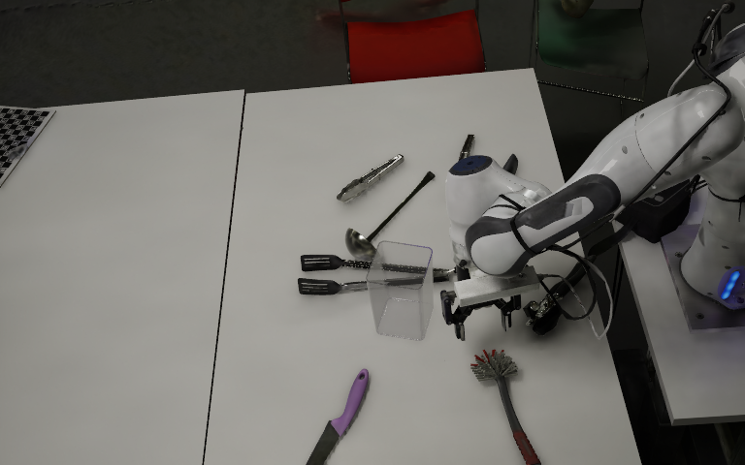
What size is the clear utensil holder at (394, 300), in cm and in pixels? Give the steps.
True size ≈ 18.8 cm
Edge pixels: (399, 243), (399, 338)
Apparent size = 338 - 243 = 95 px
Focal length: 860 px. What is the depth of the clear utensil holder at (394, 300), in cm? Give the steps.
Depth = focal length × true size / apparent size = 860 × 18.8 / 95 = 170.2 cm
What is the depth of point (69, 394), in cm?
163.5
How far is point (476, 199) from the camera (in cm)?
132.5
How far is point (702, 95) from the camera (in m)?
1.060
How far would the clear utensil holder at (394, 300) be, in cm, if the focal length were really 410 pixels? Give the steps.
Depth = focal length × true size / apparent size = 410 × 18.8 / 95 = 81.1 cm
